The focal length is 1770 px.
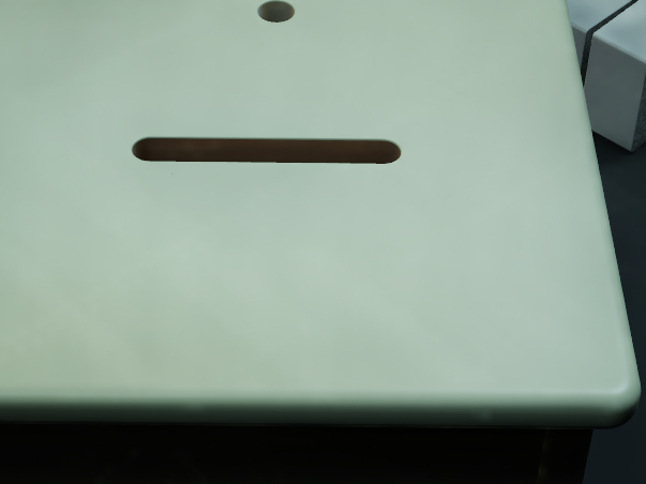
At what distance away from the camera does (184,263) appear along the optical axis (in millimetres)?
370

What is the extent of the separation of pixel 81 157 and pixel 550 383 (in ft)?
0.387

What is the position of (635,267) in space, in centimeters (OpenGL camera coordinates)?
(9.5, -0.8, -53.8)

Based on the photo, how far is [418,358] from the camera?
13.86 inches

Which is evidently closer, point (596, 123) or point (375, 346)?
point (375, 346)

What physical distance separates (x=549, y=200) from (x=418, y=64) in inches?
2.15

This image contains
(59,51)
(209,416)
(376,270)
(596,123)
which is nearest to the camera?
(209,416)

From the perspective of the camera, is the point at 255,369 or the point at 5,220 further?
the point at 5,220

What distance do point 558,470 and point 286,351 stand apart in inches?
2.56

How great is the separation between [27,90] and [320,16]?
75mm

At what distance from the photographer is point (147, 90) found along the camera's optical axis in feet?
1.350

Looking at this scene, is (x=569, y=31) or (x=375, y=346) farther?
(x=569, y=31)

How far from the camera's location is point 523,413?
0.346 meters

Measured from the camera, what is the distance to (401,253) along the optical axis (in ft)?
1.227

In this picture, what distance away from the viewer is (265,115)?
406 mm

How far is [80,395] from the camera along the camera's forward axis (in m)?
0.343

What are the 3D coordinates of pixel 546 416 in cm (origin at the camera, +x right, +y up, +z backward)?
(4.4, -3.4, -34.6)

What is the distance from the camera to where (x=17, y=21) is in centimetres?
42.9

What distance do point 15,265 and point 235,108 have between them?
2.71 inches

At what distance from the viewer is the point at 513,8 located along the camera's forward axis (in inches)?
17.30

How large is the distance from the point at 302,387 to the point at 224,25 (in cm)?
12.0

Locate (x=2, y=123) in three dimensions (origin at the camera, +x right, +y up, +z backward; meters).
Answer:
(-0.073, 0.027, -0.401)

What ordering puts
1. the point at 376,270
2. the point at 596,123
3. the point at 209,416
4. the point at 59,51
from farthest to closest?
the point at 596,123 → the point at 59,51 → the point at 376,270 → the point at 209,416
